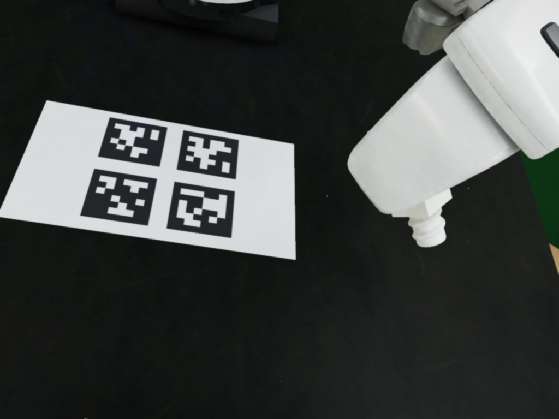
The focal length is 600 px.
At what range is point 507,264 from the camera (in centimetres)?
49.3

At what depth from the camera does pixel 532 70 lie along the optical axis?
9.37 inches

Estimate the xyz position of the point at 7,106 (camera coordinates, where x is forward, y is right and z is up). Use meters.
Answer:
(0.482, -0.218, 0.083)

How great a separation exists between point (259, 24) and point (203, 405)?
39.8cm

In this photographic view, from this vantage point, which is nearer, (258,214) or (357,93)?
(258,214)

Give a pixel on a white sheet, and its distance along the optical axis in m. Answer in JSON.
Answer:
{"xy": [256, 209], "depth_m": 0.470}

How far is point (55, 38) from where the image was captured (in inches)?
21.76

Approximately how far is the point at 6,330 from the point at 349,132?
33.5 cm

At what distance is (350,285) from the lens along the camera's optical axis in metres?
0.44

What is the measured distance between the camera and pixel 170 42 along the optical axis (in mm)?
589

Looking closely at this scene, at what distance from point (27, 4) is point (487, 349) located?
0.51 metres

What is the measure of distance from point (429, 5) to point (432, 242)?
0.15m

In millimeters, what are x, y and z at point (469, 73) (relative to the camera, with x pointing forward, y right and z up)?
(246, 78, 56)

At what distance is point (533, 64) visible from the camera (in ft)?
0.78

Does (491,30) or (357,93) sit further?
(357,93)

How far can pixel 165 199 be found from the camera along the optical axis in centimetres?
45.5

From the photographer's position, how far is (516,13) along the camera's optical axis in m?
0.24

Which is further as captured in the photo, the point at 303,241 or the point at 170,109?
the point at 170,109
